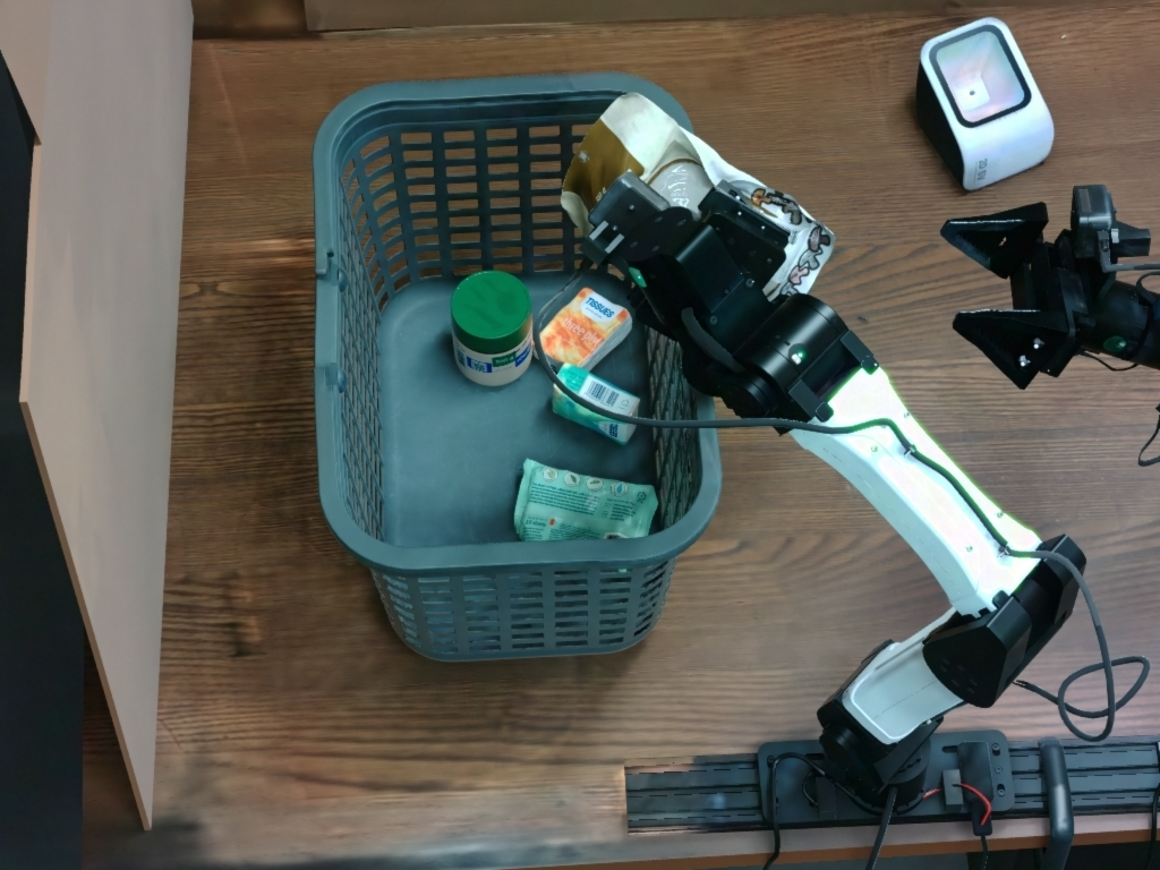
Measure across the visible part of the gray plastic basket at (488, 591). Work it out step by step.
Real span ≈ 46.6 cm
Edge pixels: (499, 77), (529, 657)
Span in pixels = sqrt((529 - 499)^2 + (657 - 77)^2) = 581 px
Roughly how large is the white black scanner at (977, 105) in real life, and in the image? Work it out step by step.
Real span ≈ 14.0 cm
Edge pixels: (943, 34), (1011, 175)
Span in pixels = sqrt((1011 - 943)^2 + (175 - 34)^2) = 157 px
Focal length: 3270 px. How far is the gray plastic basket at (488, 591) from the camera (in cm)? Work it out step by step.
Depth = focal length * real span / span in pixels = 3270 * 46.6 / 581 = 262.3 cm
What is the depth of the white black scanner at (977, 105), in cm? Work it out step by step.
Depth = focal length * real span / span in pixels = 3270 * 14.0 / 157 = 291.6 cm
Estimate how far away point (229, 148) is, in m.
2.935
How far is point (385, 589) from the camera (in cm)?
254.7
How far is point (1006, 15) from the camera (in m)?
3.002
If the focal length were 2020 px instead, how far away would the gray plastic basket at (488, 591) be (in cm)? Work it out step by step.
Depth = focal length * real span / span in pixels = 2020 * 46.6 / 581 = 162.0 cm
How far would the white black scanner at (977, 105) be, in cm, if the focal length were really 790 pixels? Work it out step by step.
Depth = focal length * real span / span in pixels = 790 * 14.0 / 157 = 70.4 cm
